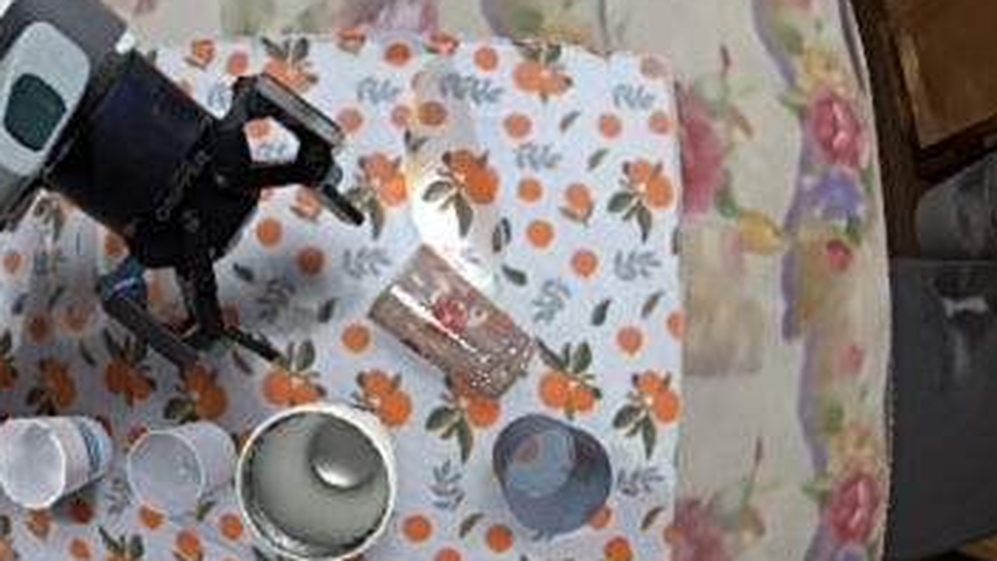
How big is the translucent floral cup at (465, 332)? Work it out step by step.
Real size ≈ 10.5 cm
Edges: (392, 277), (520, 374)
Apparent size = √((520 - 392)² + (374 - 277)²) = 161 px
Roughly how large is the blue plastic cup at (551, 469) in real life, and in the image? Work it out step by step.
Real size ≈ 7.2 cm
Edges: (512, 509), (588, 433)
Apparent size = √((588 - 512)² + (509 - 433)²) = 107 px
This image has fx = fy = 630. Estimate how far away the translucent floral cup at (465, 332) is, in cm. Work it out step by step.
Depth = focal length · real size / apparent size = 630 · 10.5 / 161 = 41.1 cm
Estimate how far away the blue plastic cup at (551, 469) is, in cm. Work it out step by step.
Depth = focal length · real size / apparent size = 630 · 7.2 / 107 = 42.4 cm
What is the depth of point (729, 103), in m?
0.75
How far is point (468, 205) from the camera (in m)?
0.47
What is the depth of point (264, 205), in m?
0.48
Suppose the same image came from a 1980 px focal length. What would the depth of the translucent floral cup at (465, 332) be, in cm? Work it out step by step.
Depth = focal length · real size / apparent size = 1980 · 10.5 / 161 = 129.1 cm
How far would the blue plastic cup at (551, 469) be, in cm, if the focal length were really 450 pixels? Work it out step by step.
Depth = focal length · real size / apparent size = 450 · 7.2 / 107 = 30.3 cm
